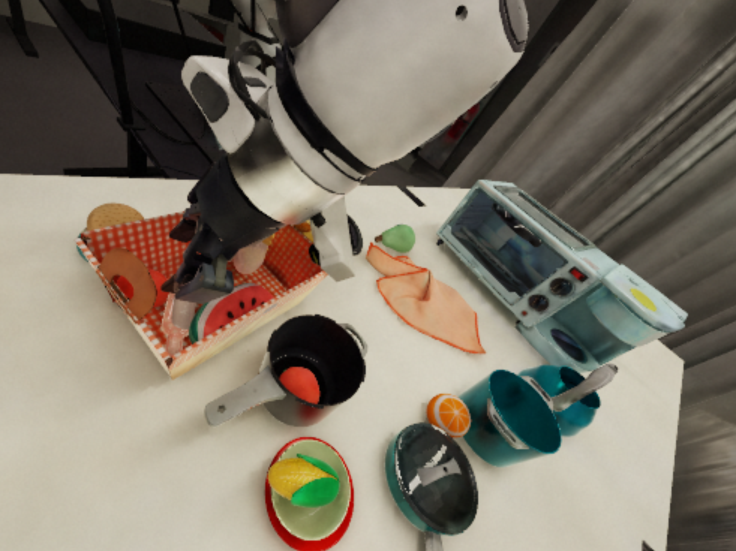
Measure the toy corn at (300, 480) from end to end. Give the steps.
Real size ≈ 7.1 cm
Edges: (268, 474), (338, 488)
Size in the image = sqrt((338 - 268)^2 + (488 - 474)^2) = 71 px
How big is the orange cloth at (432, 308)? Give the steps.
Real size ≈ 29.4 cm
Edges: (365, 257), (482, 346)
Size in the image = sqrt((482 - 365)^2 + (346 - 257)^2) = 147 px
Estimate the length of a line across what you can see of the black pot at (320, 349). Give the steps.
Real size ≈ 9.3 cm
Edges: (263, 360), (326, 416)
Size in the image = sqrt((326 - 263)^2 + (416 - 360)^2) = 84 px
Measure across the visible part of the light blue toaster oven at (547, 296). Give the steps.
Real size ≈ 21.3 cm
Edges: (520, 333), (581, 251)
Size in the image = sqrt((581 - 520)^2 + (333 - 251)^2) = 102 px
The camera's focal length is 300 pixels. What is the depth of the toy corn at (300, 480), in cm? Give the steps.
Depth = focal length * real size / size in the image = 300 * 7.1 / 71 = 30.0 cm
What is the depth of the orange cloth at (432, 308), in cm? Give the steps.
Depth = focal length * real size / size in the image = 300 * 29.4 / 147 = 60.0 cm
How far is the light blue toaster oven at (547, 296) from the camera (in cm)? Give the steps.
Depth = focal length * real size / size in the image = 300 * 21.3 / 102 = 62.6 cm
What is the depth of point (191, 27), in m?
1.25
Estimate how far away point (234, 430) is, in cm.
34.1
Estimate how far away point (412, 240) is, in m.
0.72
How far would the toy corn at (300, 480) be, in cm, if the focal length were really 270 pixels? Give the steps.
Depth = focal length * real size / size in the image = 270 * 7.1 / 71 = 27.0 cm
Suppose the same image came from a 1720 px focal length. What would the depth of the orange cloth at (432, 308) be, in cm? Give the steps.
Depth = focal length * real size / size in the image = 1720 * 29.4 / 147 = 344.0 cm
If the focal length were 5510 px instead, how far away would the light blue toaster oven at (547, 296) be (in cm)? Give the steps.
Depth = focal length * real size / size in the image = 5510 * 21.3 / 102 = 1150.6 cm
